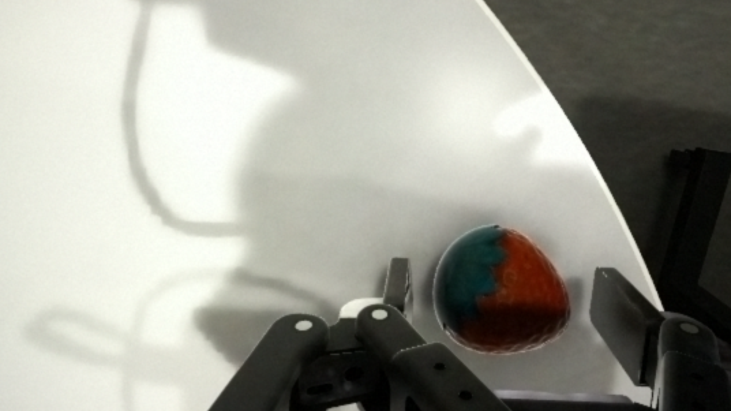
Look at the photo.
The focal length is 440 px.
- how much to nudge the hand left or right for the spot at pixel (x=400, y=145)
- Left: 37 millimeters
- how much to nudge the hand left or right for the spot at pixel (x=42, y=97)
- Left: 167 millimeters
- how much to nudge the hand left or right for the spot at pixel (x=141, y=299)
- Left: 142 millimeters
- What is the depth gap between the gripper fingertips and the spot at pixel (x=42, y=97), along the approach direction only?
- 8 millimeters
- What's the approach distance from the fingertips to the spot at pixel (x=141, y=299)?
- 8 millimeters
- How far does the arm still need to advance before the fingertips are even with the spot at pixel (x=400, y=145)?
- 9 millimeters
